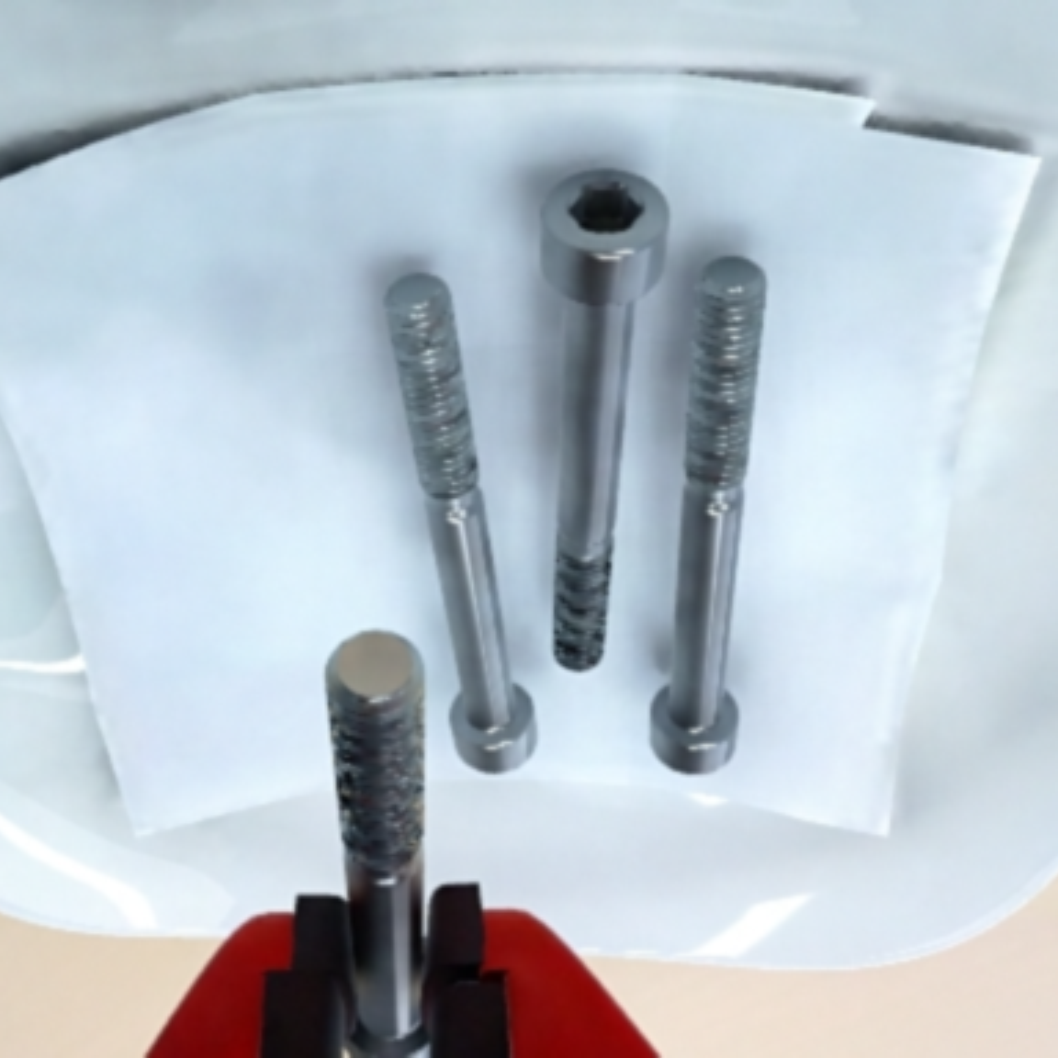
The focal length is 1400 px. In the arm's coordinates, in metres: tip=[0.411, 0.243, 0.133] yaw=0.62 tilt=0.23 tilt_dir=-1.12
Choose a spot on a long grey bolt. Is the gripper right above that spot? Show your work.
Long grey bolt: pixel (604, 216)
Going straight down, the gripper lands at: (525, 543)
Offset right in the image ≈ 0.003 m
Offset up in the image ≈ 0.048 m
Image right, in the arm's axes = (cos(yaw), sin(yaw)) = (cos(0.62), sin(0.62)) = (0.814, 0.581)
Image up, in the arm's axes = (-sin(yaw), cos(yaw)) = (-0.581, 0.814)
Move = offset right * image right + offset up * image up = 0.003 * (0.814, 0.581) + 0.048 * (-0.581, 0.814) = (-0.025, 0.041) m
Goal = tip + move = (0.411, 0.243) + (-0.025, 0.041) = (0.386, 0.284) m
Length of the move = sqrt((-0.025)^2 + 0.041^2) = 0.048 m
Lined up (within 0.02 m)? 0.048 >= 0.02, so no
